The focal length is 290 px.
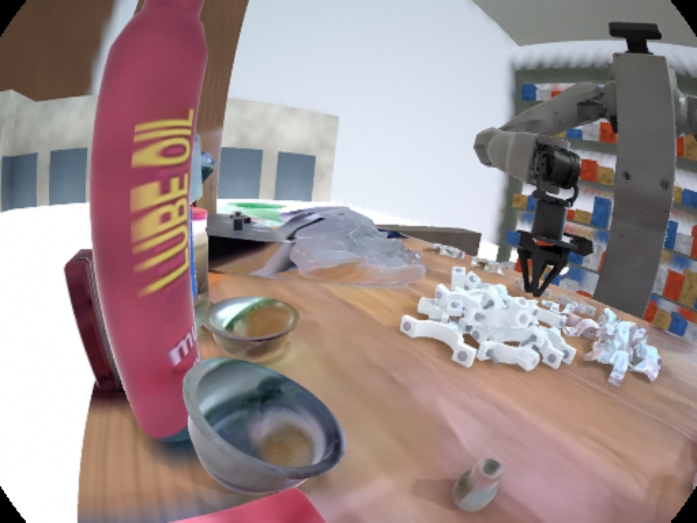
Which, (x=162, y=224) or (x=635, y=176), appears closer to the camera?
(x=162, y=224)

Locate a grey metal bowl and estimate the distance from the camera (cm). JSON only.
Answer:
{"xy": [240, 403], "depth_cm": 14.1}

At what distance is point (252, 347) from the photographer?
0.194 metres

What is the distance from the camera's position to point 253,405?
5.71 inches

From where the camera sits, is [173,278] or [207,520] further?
[173,278]

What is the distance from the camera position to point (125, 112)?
0.248 feet

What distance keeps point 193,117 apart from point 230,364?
12.4cm

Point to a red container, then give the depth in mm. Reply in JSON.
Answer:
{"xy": [143, 341], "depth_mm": 103}

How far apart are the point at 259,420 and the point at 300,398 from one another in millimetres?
29

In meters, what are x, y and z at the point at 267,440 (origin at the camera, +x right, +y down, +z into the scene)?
(-0.046, 0.102, 0.136)

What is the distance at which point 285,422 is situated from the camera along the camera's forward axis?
14.3cm

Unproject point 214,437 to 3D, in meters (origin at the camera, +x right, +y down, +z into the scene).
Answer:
(-0.047, 0.062, 0.079)

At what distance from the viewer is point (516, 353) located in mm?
238

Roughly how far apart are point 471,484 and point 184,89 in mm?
224

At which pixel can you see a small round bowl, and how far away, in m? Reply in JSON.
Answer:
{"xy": [251, 339], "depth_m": 0.185}

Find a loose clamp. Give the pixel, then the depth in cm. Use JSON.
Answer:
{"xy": [601, 357], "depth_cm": 22.4}

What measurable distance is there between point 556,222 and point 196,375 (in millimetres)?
475

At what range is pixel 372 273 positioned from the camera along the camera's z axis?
0.429m

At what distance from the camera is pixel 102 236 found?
0.086 meters

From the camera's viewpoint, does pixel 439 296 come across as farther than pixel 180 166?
Yes

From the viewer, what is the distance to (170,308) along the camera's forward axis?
111 millimetres
